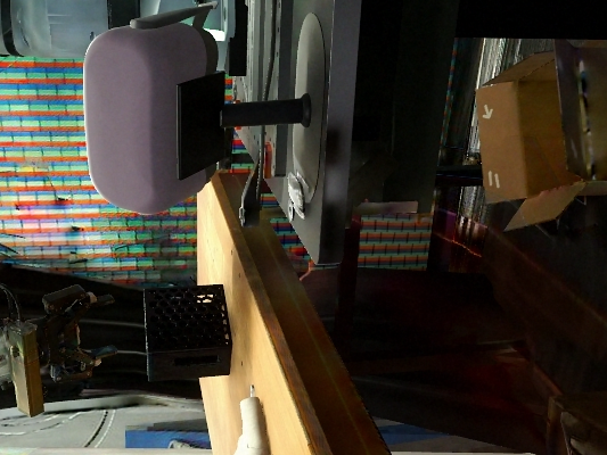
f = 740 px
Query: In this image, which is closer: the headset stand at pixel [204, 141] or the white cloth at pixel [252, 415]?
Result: The headset stand
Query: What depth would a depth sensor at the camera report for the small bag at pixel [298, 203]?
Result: 74.7 cm
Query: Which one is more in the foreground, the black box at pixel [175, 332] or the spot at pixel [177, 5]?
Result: The spot at pixel [177, 5]
